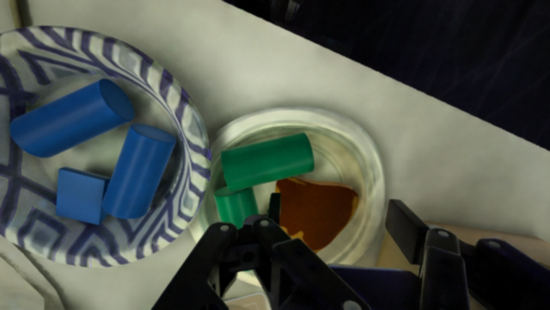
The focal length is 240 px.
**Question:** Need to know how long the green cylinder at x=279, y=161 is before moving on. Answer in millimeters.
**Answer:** About 60 millimeters, I think.

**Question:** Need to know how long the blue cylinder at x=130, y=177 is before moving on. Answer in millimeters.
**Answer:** About 65 millimeters, I think.

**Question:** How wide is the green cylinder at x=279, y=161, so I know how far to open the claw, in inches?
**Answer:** Close to 1.1 inches.

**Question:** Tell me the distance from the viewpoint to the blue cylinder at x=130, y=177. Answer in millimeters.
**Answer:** It's about 153 millimeters away.

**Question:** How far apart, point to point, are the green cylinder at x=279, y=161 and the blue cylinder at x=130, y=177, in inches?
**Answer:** Roughly 3.8 inches.

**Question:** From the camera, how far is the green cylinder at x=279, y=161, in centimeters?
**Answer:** 15.6 centimeters.

